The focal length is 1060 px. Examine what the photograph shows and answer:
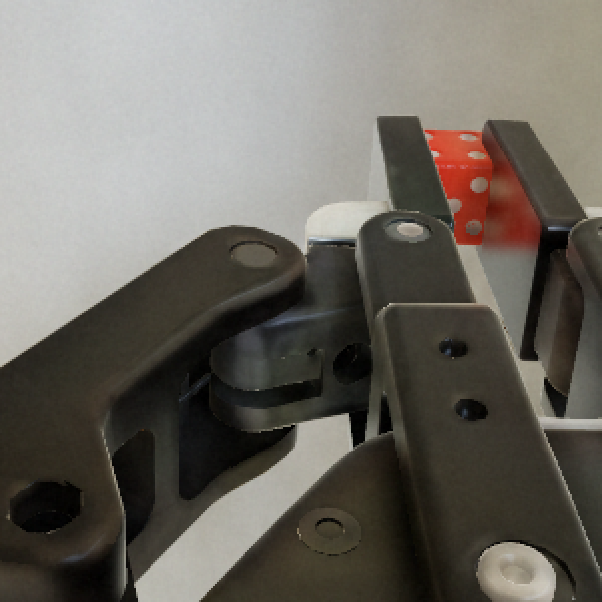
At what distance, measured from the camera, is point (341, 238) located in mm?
135

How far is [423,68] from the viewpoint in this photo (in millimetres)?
241

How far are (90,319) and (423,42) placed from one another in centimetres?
15.2

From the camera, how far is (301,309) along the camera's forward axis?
4.72 inches

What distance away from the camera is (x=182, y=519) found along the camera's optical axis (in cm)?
11.7

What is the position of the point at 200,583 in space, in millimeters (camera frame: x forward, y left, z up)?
(328, 30, -84)

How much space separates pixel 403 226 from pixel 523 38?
0.127 meters

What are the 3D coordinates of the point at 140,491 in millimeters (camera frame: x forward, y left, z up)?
(111, 16, -19)

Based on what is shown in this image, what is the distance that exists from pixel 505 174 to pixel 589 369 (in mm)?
42

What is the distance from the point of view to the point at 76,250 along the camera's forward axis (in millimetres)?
265

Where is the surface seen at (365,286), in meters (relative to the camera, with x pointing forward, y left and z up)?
(0.117, -0.007, 0.002)

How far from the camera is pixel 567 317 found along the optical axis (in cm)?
13.1

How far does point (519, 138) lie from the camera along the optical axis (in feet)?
0.518

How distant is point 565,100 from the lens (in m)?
0.246

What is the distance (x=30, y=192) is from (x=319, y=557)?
189mm

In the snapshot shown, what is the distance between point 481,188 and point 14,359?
8.6 cm

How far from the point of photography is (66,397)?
0.096 metres
